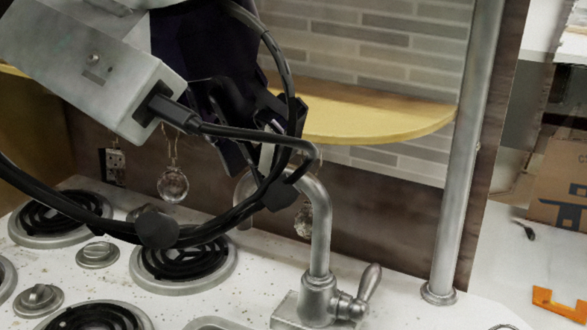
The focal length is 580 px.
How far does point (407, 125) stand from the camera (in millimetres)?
534

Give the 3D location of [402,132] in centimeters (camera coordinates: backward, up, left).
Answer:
(-52.1, 2.9, -9.8)

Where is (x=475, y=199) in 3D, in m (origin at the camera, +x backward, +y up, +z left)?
(-0.640, -0.038, -0.202)

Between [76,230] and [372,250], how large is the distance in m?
0.395

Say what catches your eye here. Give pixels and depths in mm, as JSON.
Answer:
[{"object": "hob knob", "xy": [99, 253], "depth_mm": 737}, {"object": "tap spout", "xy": [318, 238], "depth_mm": 581}, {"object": "big carton", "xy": [585, 168], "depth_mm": 1695}, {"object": "hanging utensil", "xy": [168, 187], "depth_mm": 763}]

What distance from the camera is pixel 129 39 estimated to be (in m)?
0.284

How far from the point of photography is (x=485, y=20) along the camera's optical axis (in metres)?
0.525

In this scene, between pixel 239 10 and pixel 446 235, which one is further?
pixel 446 235

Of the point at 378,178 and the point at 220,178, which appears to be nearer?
the point at 378,178

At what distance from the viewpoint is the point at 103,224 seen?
9.99 inches

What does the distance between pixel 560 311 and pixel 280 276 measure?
105.3 centimetres

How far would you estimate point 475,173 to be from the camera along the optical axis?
627 millimetres

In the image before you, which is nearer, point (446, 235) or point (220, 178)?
point (446, 235)

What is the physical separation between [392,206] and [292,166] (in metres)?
0.184

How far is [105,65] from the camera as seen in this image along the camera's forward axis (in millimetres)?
273

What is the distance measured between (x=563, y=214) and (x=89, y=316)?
5.153ft

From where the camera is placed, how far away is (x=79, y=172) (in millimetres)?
929

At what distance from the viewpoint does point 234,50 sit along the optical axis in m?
0.339
